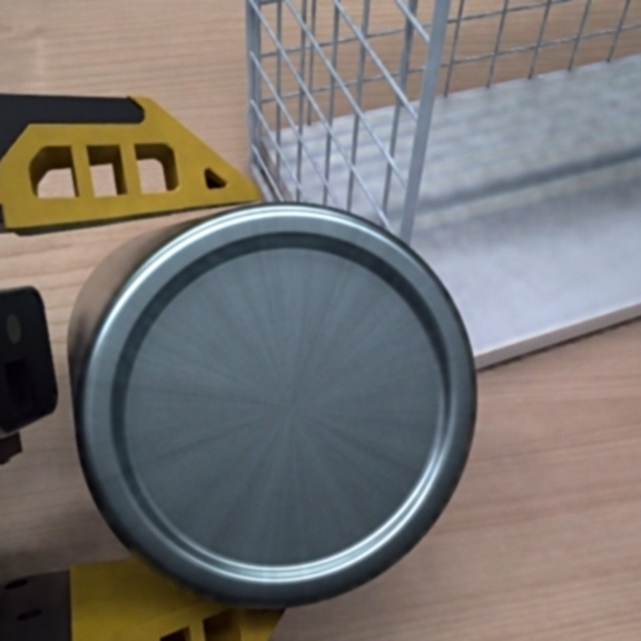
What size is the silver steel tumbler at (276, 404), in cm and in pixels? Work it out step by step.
Real size ≈ 8.5 cm
Edge pixels: (75, 438), (476, 371)
Apparent size = √((476 - 75)² + (438 - 371)²) = 407 px
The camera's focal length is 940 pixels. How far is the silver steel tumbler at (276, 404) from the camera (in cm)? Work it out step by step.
Distance = focal length · real size / apparent size = 940 · 8.5 / 407 = 19.6 cm
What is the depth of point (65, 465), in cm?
34.7
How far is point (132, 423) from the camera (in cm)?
18.6
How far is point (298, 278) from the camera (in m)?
0.196
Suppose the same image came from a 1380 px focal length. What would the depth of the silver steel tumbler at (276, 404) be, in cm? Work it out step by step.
Distance = focal length · real size / apparent size = 1380 · 8.5 / 407 = 28.8 cm
